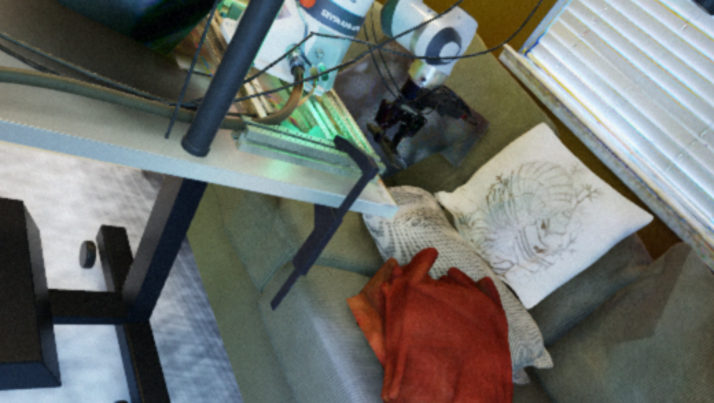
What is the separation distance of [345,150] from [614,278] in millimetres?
855

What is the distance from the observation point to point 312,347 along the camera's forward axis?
110.1 centimetres

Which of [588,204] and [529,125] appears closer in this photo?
[588,204]

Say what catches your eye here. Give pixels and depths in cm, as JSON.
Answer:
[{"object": "white pillow", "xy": [558, 200], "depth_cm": 141.8}, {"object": "red blanket", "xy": [455, 358], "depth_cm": 103.8}]

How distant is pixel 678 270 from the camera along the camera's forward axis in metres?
1.311

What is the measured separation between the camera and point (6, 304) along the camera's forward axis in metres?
1.071

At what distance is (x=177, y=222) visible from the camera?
116.4 centimetres

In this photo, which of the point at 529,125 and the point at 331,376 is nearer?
the point at 331,376

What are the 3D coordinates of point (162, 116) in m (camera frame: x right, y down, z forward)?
(-0.247, -0.105, 0.748)

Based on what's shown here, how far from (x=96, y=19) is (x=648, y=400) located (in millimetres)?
1300

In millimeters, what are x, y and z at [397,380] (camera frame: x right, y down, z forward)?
(76, 332, 1013)

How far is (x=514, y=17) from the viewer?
227.3cm

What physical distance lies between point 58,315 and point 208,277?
455 mm

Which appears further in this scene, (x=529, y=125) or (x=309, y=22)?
(x=529, y=125)

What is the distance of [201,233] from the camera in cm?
168.2

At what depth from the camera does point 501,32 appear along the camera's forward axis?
90.80 inches

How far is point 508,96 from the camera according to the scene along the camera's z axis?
179.2cm

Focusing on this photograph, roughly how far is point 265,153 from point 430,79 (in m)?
0.610
